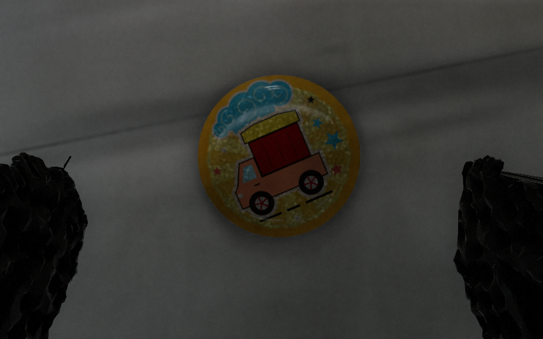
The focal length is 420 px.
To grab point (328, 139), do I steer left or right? right
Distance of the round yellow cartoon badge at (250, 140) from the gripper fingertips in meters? 0.033
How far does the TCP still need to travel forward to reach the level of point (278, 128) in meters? 0.033
